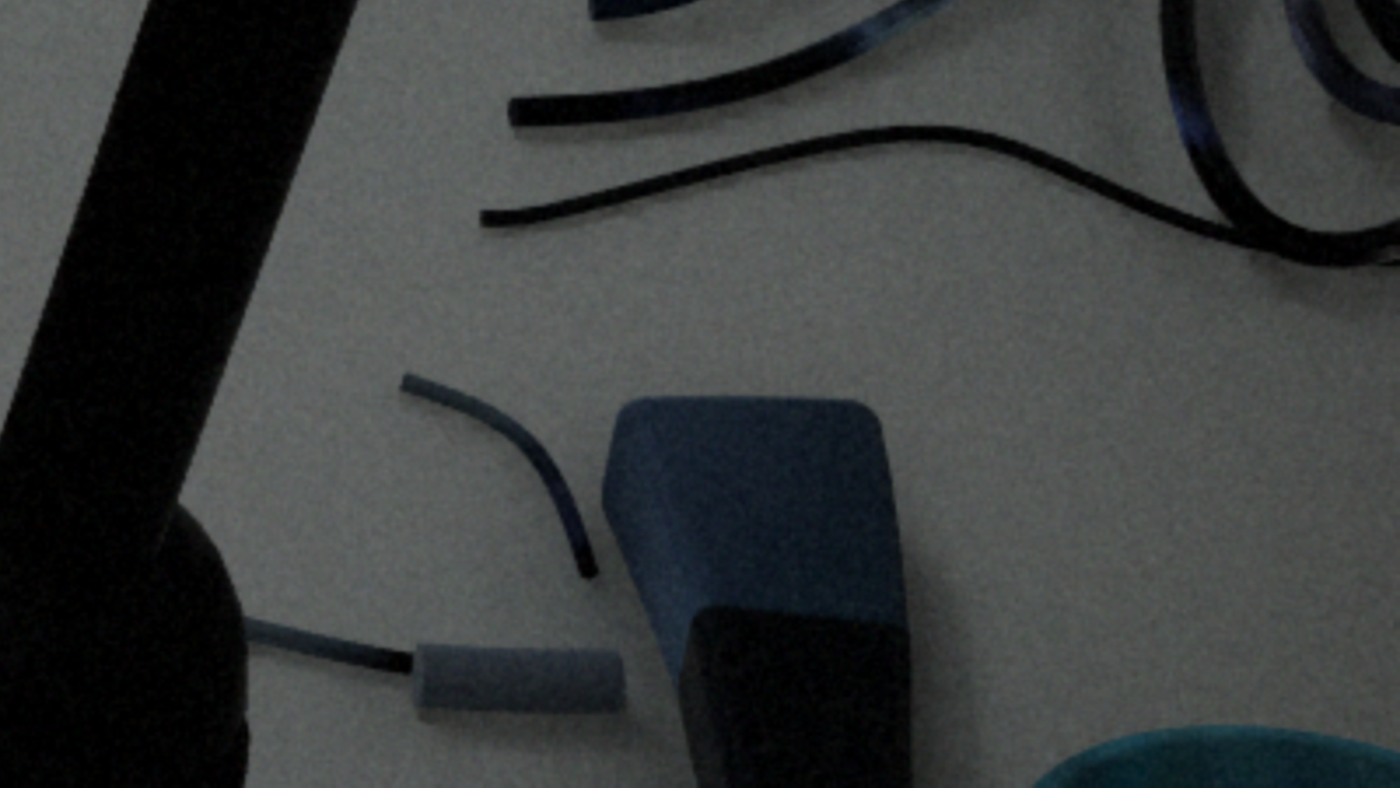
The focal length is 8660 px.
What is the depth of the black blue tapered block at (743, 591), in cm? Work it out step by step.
Real span ≈ 3.8 cm
Opposite edges: (637, 591), (906, 591)
Span in the image = 906 - 637 = 269 px
Distance from the camera = focal length * real span / span in the image = 8660 * 3.8 / 269 = 122.3 cm
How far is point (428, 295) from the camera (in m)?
1.25
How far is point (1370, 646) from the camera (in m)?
1.21
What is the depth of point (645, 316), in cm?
125.6
